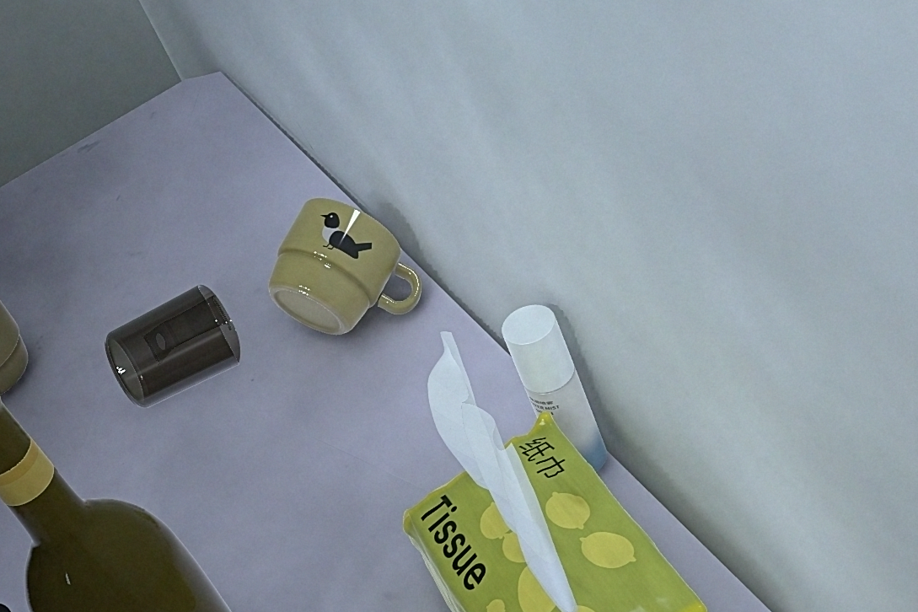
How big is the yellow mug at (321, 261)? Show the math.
True size ~ 8.2 cm
Endpoints: (283, 241), (380, 293)
Size in the image = sqrt((380 - 283)**2 + (293 - 241)**2) = 110 px
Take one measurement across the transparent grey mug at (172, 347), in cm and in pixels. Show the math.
True size ~ 6.6 cm
Endpoints: (153, 308), (192, 386)
Size in the image = sqrt((192 - 153)**2 + (386 - 308)**2) = 87 px
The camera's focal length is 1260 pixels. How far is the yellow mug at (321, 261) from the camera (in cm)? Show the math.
Distance from the camera = focal length * true size / size in the image = 1260 * 8.2 / 110 = 93.9 cm
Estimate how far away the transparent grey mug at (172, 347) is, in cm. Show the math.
Distance from the camera = focal length * true size / size in the image = 1260 * 6.6 / 87 = 95.6 cm
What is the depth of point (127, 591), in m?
0.62
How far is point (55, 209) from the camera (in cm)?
128.1
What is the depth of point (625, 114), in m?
0.49
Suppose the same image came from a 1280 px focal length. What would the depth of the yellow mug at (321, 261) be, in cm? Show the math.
Distance from the camera = focal length * true size / size in the image = 1280 * 8.2 / 110 = 95.4 cm
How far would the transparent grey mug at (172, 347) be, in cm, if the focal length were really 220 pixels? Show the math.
Distance from the camera = focal length * true size / size in the image = 220 * 6.6 / 87 = 16.7 cm
